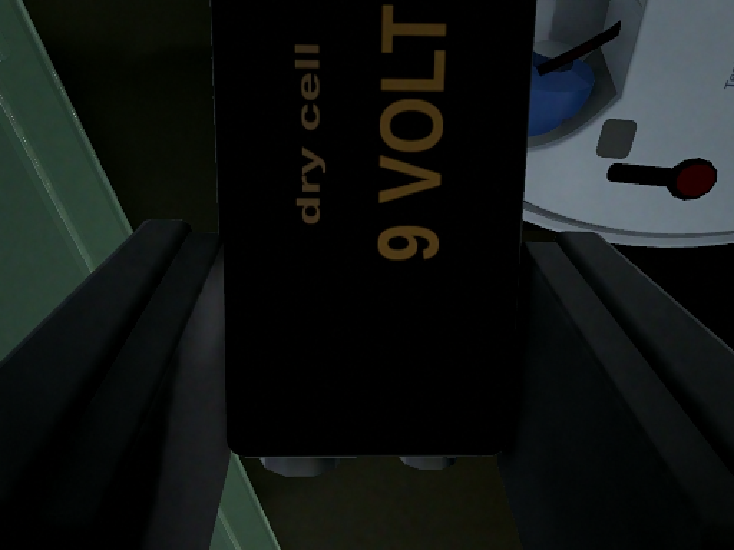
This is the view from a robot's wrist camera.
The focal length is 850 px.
> Looking at this photo, is pixel x=625, y=153 or pixel x=304, y=363 farther from where the picture was taken?
pixel x=625, y=153
> What is the depth value of pixel x=212, y=39?
6.6 cm
> the depth at the black battery near x=425, y=123?
6.7 cm
> distance camera pixel x=412, y=172
6.8 cm
> Measure pixel x=625, y=153 to the black battery near x=425, y=123, straight line.
5.6 cm
> Please give distance of pixel x=412, y=172 from pixel x=238, y=90.
1.5 cm
> Camera-to-pixel x=204, y=436 range?
6.2 cm
> Q: distance between pixel x=204, y=436 and pixel x=304, y=363?
1.3 cm
